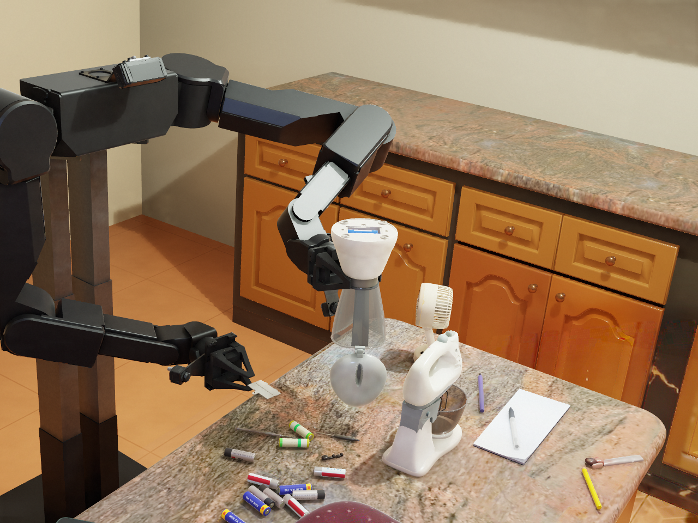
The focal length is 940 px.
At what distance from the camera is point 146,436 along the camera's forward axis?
119.13 inches

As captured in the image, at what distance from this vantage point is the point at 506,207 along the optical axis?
290.3 cm

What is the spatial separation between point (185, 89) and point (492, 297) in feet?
5.060

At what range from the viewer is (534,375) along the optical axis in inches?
72.29

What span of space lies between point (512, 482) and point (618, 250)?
1.395 meters

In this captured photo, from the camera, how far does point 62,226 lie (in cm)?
179.3

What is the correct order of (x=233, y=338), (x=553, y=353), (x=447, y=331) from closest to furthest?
(x=447, y=331) → (x=233, y=338) → (x=553, y=353)

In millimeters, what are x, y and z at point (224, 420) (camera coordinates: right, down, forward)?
(-213, 272, 1612)

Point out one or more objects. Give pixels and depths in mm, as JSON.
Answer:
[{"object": "cream desk fan", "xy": [433, 302], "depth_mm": 1762}, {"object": "white stand mixer", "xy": [419, 390], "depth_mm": 1467}, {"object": "white notepad", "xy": [537, 407], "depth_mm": 1719}, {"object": "kitchen appliance", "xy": [354, 254], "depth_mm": 1506}]

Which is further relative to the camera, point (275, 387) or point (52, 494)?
point (52, 494)

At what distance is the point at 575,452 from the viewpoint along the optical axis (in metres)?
1.608

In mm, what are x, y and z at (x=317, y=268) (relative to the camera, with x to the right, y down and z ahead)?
(-54, 12, 1588)

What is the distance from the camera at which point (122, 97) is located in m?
1.646

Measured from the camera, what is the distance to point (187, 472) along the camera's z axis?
1476 mm

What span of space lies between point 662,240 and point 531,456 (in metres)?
1.298

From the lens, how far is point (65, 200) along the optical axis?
1780mm

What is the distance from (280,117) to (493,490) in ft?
2.619

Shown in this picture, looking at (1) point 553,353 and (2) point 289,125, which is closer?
(2) point 289,125
